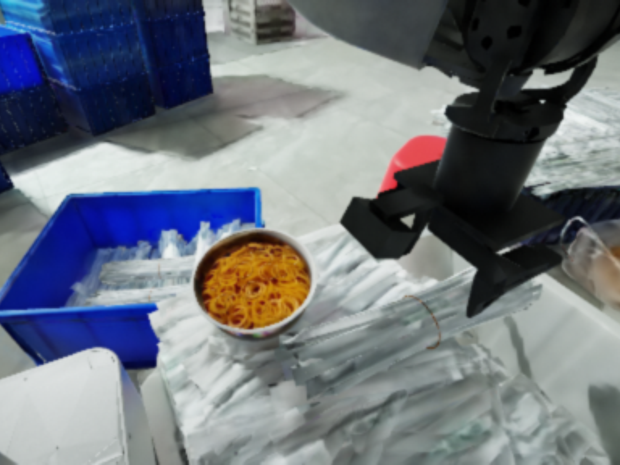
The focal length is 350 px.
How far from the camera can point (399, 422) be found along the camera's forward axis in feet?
1.10

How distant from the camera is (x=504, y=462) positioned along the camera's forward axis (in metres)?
0.35

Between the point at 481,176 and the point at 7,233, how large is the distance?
4.709ft

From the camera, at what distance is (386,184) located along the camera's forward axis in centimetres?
97.8

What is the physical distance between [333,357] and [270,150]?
1447 mm

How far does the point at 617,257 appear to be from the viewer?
100.2cm

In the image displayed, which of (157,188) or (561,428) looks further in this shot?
(157,188)

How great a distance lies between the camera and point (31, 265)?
715 millimetres

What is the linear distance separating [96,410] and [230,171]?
1.13m

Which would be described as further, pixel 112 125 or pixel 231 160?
pixel 112 125

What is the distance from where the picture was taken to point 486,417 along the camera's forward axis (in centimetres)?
37.4

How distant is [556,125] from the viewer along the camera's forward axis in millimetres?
214

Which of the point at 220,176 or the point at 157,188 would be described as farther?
the point at 220,176

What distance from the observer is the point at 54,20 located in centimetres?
134.7

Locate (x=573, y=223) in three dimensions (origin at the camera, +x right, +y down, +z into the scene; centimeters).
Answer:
(84.1, -3.0, 118.7)

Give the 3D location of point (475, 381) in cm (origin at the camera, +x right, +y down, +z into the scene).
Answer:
(17.0, 15.6, 37.7)

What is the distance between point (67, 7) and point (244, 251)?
1.67 m
